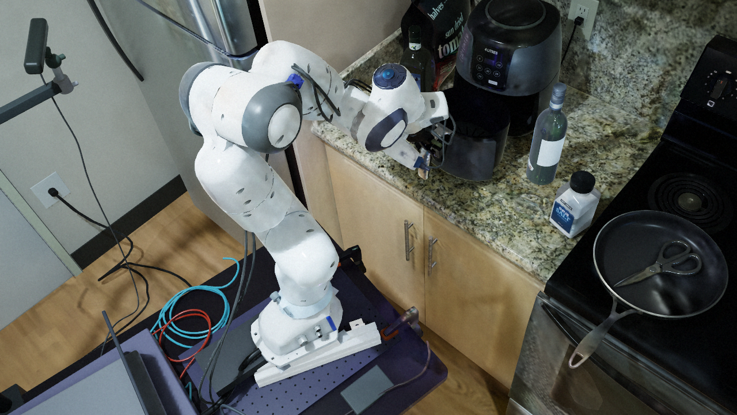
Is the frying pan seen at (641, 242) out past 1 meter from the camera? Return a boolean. True
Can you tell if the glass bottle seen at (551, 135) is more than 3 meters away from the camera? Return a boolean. False
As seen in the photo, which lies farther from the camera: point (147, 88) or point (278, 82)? Point (147, 88).
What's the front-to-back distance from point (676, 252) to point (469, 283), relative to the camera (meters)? 0.43 meters.
